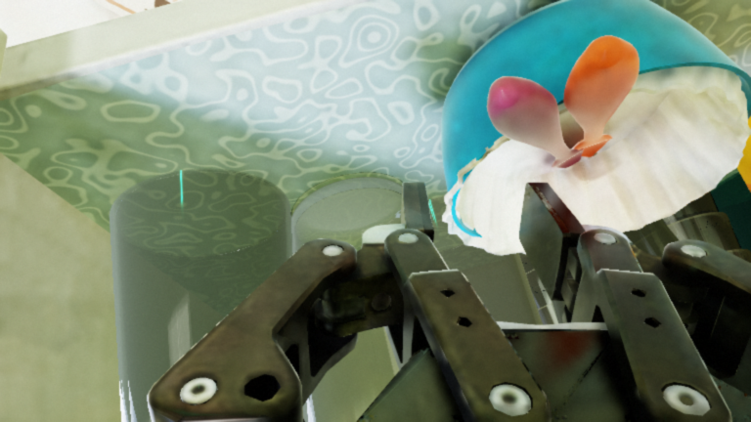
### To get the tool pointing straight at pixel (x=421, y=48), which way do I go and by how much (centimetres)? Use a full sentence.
Getting the TCP in line with pixel (x=421, y=48) takes 1.4cm left and 4.6cm up.

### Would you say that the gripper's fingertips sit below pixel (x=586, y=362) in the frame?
No.

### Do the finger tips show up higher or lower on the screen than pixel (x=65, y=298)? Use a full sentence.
In the frame, the finger tips appear higher than pixel (x=65, y=298).

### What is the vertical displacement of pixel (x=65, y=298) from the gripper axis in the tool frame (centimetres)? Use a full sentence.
The TCP, moving up or down in the tool frame to center on pixel (x=65, y=298), needs to go 5.4cm down.

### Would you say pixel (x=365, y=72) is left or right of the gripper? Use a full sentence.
In the photo, pixel (x=365, y=72) is found to the left of the gripper.

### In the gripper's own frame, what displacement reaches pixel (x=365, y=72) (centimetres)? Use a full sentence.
The fingertips will meet pixel (x=365, y=72) after a gripper-frame move of 3.6cm left, 3.6cm up and 5.2cm forward.

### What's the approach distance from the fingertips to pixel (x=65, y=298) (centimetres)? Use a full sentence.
The forward distance from the fingertips along the gripper's axis to pixel (x=65, y=298) is 2.8cm.

